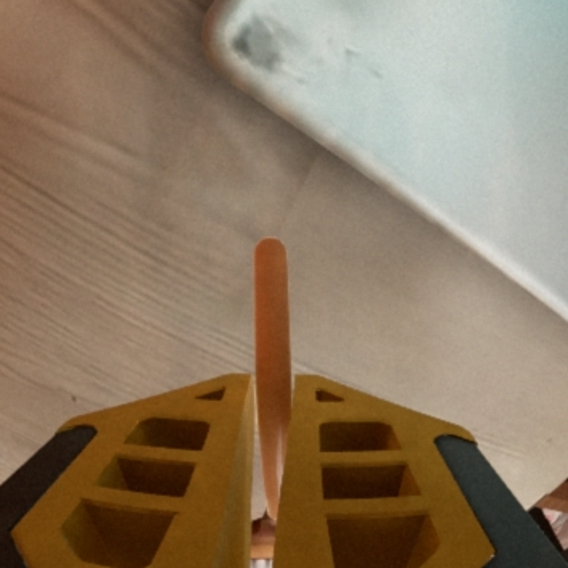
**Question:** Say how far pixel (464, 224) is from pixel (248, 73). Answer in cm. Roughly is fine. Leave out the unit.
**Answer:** 7

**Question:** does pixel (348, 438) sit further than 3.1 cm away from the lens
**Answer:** yes

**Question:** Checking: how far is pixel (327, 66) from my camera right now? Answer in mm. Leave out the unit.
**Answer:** 108

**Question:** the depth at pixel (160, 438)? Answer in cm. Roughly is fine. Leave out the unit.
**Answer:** 7

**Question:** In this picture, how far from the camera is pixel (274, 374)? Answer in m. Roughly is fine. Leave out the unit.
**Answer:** 0.08

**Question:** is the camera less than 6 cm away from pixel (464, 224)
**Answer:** no

